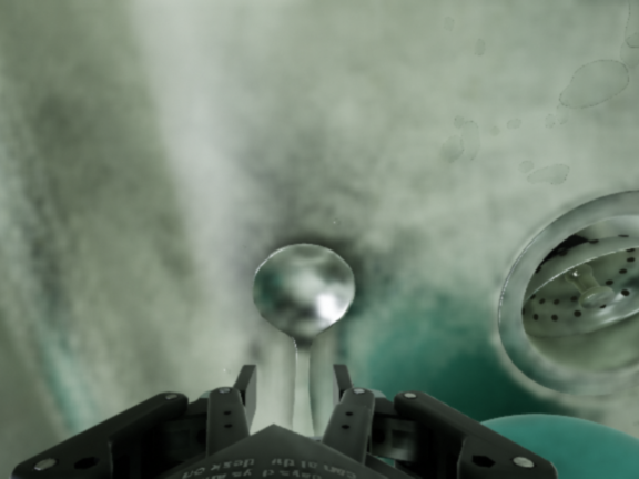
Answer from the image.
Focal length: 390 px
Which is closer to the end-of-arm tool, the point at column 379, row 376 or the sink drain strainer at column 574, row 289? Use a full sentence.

Of the point at column 379, row 376 and the sink drain strainer, the manipulator's fingertips sit nearer to the point at column 379, row 376.

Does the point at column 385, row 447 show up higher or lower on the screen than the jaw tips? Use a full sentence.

In the image, the point at column 385, row 447 appears lower than the jaw tips.

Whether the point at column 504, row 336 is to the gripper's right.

Yes

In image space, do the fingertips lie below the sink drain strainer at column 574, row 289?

Yes.

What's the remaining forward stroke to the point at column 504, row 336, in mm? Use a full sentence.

To be level with the point at column 504, row 336, the gripper must still advance 7 mm.

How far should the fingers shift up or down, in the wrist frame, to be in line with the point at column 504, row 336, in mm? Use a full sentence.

In the gripper frame, the vertical correction needed to align with the point at column 504, row 336 is 22 mm up.

